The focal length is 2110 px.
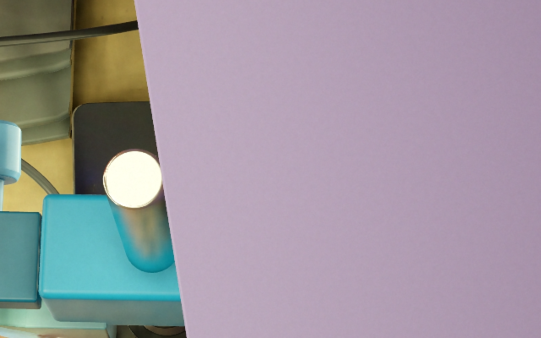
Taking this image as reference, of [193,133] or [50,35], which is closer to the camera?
[193,133]

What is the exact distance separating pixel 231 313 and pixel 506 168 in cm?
12.0

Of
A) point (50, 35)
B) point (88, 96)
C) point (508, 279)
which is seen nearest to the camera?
point (508, 279)

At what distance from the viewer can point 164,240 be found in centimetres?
114.2

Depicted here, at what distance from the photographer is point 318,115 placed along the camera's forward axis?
814 mm

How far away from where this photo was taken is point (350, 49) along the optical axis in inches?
32.32

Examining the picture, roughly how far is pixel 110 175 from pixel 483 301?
30.8 centimetres

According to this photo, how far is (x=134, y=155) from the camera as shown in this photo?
1057 millimetres

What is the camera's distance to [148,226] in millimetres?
1092

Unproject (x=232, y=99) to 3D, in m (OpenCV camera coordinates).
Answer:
(-0.015, -0.027, 0.816)

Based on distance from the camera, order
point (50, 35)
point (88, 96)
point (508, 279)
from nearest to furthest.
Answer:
point (508, 279) < point (50, 35) < point (88, 96)

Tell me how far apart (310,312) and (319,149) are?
6.3 centimetres

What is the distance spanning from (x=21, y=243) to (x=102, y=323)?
0.087m

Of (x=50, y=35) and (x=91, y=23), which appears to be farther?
(x=91, y=23)

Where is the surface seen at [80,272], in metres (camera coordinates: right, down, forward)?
(-0.109, 0.060, 1.211)

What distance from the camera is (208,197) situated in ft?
2.647

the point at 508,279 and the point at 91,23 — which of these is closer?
the point at 508,279

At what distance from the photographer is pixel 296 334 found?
794 mm

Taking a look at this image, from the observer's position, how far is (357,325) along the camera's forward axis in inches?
31.29

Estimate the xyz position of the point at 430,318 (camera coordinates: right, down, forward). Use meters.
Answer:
(0.060, 0.056, 0.796)

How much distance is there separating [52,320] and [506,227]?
1.763 ft

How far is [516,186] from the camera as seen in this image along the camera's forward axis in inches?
31.80

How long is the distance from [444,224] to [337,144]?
51mm
